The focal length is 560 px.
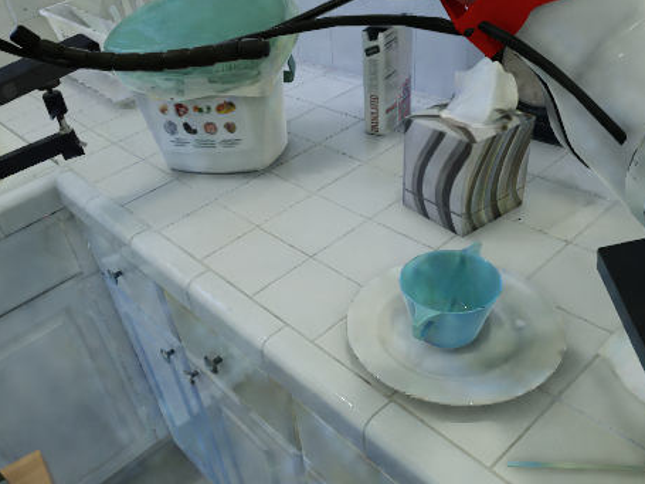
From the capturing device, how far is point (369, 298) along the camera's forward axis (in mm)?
634

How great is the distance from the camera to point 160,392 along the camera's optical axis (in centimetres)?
127.5

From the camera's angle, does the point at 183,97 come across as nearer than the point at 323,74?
Yes

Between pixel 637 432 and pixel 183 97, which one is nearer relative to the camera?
pixel 637 432

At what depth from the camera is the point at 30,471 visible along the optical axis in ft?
2.096

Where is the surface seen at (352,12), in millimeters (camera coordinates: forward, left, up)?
(1154, -52, 440)

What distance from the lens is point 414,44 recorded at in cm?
108.0

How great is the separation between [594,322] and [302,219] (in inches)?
15.37

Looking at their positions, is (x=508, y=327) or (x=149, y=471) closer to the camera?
(x=508, y=327)

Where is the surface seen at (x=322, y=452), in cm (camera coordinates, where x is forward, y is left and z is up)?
(66.4, 0.0, -25.7)

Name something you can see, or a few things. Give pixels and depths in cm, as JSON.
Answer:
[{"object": "striped tissue box", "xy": [471, 178], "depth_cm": 69.4}, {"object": "sugar carton", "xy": [396, 73], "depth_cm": 96.2}]

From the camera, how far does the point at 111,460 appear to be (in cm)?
137.7

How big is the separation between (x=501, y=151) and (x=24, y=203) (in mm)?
773

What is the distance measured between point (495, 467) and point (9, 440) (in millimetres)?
1086

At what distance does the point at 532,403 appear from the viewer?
0.531m

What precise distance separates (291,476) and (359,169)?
0.484 metres

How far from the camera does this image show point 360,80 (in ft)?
3.951

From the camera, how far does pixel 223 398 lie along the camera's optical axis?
2.879 feet
